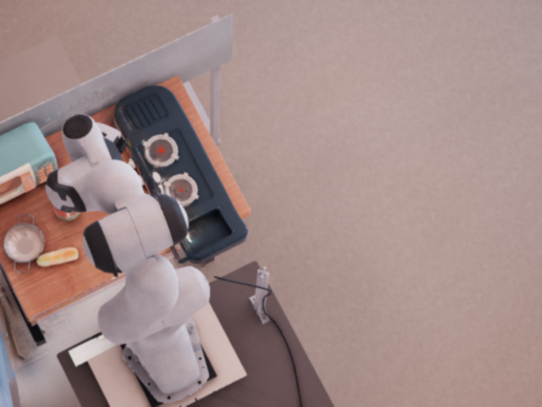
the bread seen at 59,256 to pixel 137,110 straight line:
0.41 metres
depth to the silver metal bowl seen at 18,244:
4.47 metres
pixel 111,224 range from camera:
3.75 metres
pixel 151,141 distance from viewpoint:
4.51 metres
